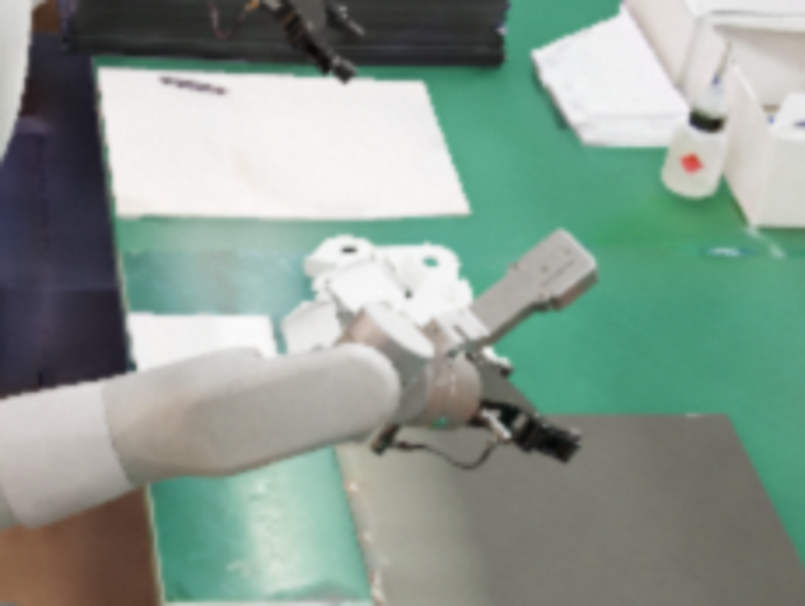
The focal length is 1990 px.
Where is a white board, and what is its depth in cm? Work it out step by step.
Location: (327, 148)
Edge pixels: (108, 143), (443, 143)
Apparent size = 443 - 108 = 335 px
Actual size ≈ 37.4 cm
Distance = focal length * actual size / apparent size = 1990 * 37.4 / 335 = 222.2 cm
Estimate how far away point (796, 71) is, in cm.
230.2
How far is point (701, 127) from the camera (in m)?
2.121
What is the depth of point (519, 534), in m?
1.698
